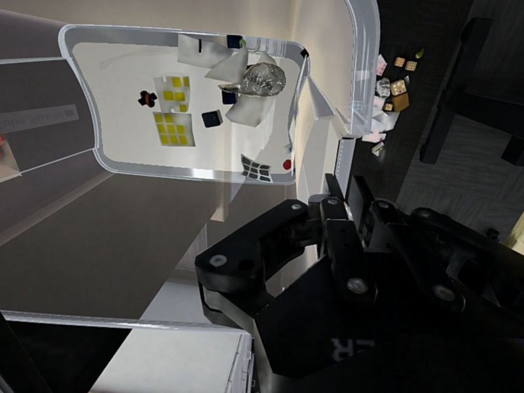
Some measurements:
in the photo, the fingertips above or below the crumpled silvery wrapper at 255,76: Below
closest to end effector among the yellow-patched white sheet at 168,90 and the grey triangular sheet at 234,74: The grey triangular sheet
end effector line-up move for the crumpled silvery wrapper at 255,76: Left 9.6 centimetres, up 6.0 centimetres
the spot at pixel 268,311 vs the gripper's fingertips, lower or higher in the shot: Lower
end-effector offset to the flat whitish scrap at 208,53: Left 16.7 centimetres, up 9.0 centimetres, forward 26.8 centimetres
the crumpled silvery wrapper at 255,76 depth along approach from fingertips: 24.6 centimetres
